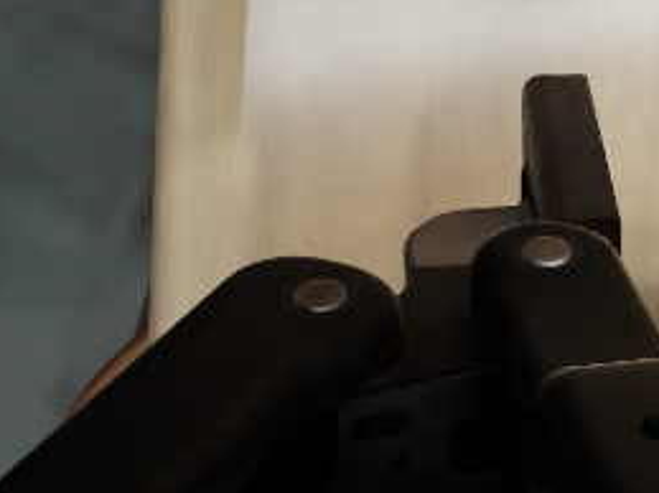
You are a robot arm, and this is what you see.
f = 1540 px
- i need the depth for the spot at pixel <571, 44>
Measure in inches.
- Approx. 9.8 inches
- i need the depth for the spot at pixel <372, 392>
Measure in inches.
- Approx. 4.5 inches
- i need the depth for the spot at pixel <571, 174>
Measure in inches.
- Approx. 5.5 inches
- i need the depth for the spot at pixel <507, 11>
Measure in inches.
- Approx. 9.7 inches
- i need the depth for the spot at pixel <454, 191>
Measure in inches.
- Approx. 10.1 inches
